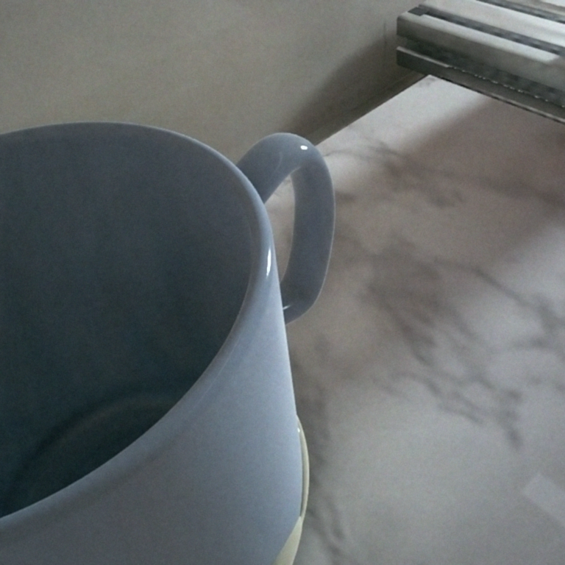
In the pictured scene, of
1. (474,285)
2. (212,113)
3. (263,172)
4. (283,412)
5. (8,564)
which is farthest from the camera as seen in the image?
(212,113)

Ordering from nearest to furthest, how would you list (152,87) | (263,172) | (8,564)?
(8,564) < (263,172) < (152,87)

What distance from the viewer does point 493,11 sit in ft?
1.143

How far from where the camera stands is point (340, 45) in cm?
35.1

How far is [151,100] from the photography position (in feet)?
0.943

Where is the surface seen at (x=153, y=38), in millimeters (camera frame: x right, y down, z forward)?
(-56, -106, 273)

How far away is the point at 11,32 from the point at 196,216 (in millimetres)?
154

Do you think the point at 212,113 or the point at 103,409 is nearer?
the point at 103,409

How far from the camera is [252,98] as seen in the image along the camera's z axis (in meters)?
0.327

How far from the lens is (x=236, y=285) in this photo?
135mm

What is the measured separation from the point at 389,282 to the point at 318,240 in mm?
58

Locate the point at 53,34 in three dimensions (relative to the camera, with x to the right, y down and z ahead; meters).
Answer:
(-0.089, -0.096, 0.243)

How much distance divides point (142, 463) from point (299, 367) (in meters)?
0.124

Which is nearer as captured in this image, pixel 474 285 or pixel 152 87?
pixel 474 285

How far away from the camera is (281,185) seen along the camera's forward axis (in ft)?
0.852

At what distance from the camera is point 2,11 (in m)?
0.227

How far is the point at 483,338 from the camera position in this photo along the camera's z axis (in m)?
0.194

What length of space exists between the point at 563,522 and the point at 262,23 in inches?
9.99

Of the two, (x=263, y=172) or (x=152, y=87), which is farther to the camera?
(x=152, y=87)

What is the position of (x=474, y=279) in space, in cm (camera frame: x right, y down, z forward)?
(6.5, -0.1, 21.1)

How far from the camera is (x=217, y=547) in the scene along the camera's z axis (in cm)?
9.9

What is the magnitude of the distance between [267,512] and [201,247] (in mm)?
57

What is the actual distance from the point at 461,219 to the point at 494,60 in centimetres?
13.7
